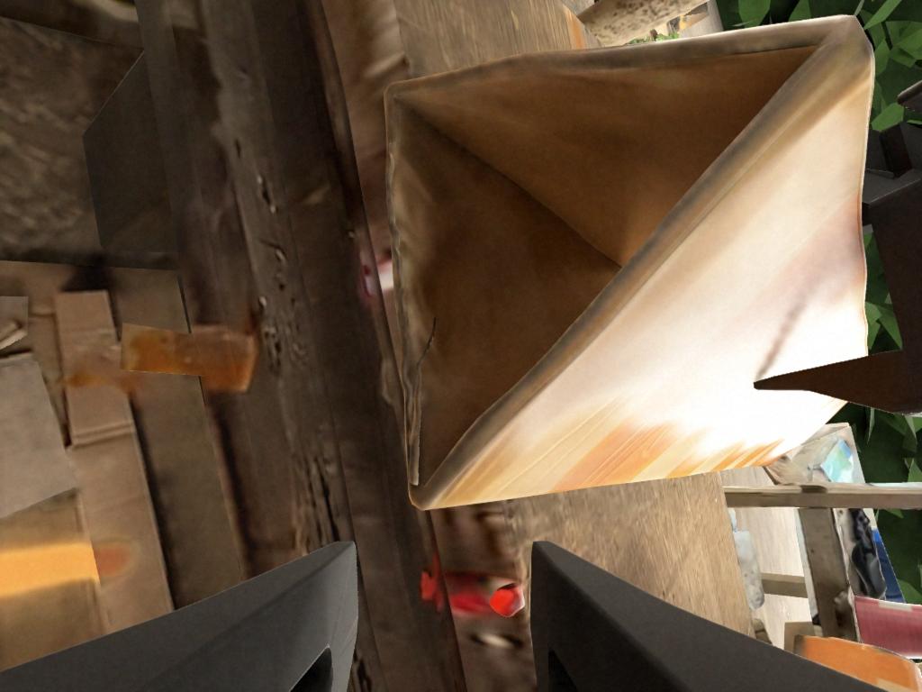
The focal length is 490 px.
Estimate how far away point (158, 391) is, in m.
0.35
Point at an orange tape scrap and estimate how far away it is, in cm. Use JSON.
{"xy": [171, 351], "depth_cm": 22.6}
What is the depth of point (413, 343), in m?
0.14
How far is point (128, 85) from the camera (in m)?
0.30
